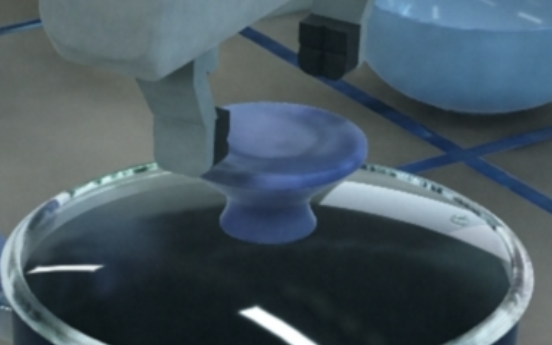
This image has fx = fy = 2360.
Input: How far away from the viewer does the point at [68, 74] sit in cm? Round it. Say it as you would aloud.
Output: One hundred fourteen centimetres.
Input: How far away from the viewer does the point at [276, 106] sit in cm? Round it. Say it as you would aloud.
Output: Seventy-seven centimetres.
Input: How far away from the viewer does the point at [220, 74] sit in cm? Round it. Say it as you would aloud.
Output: One hundred fifteen centimetres.
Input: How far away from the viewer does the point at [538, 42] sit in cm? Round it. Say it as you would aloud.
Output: One hundred six centimetres.
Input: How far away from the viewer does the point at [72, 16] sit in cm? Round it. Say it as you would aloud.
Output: Sixty-three centimetres.
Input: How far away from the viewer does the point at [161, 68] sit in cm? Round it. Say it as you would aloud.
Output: Sixty-four centimetres.
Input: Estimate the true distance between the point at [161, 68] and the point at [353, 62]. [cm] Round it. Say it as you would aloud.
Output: Fourteen centimetres.
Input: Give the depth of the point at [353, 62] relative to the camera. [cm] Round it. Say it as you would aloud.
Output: Seventy-seven centimetres.
